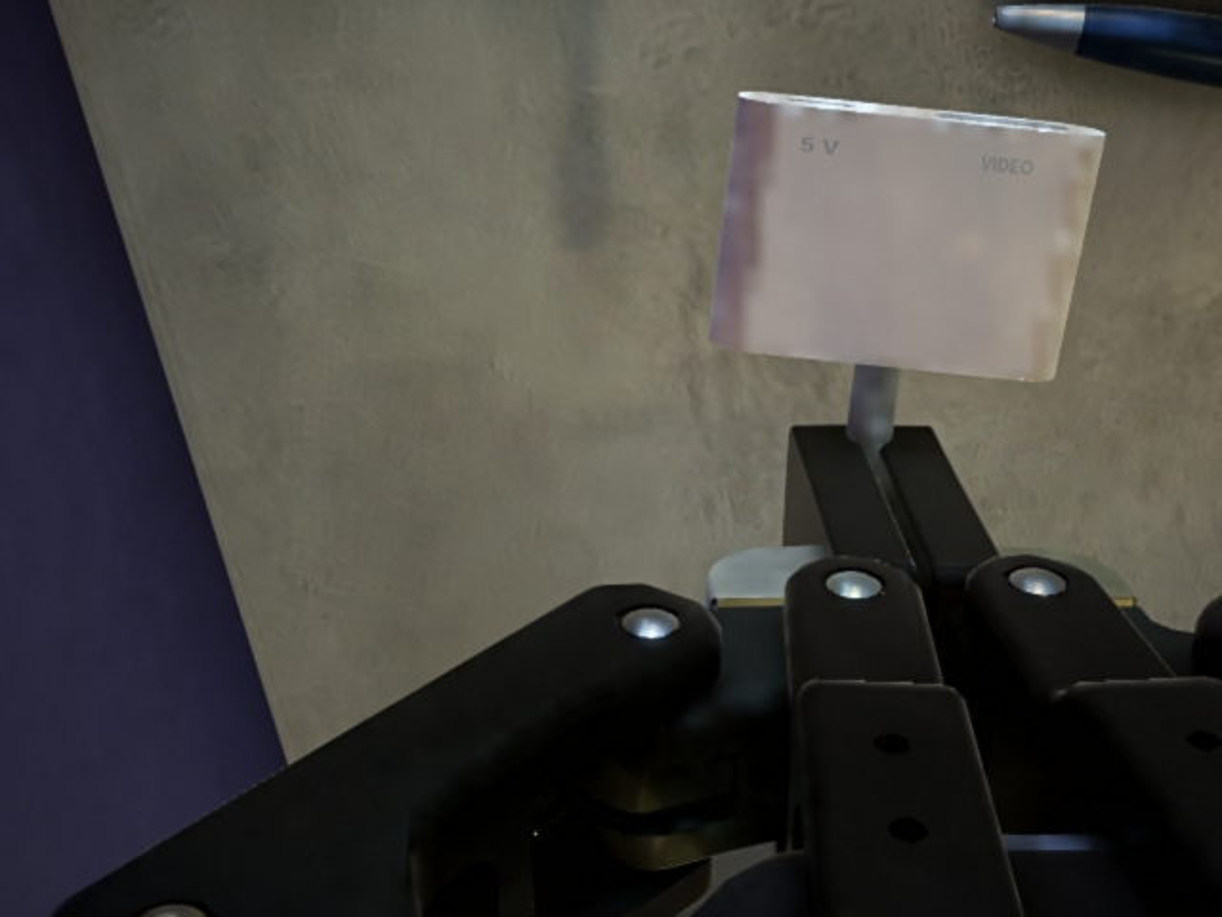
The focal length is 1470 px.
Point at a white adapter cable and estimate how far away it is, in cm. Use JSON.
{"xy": [886, 195], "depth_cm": 14.9}
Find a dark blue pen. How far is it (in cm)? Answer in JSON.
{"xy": [1165, 44], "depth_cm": 23.6}
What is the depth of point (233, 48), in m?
0.27
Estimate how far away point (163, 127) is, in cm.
28.4
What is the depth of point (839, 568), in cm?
12.8
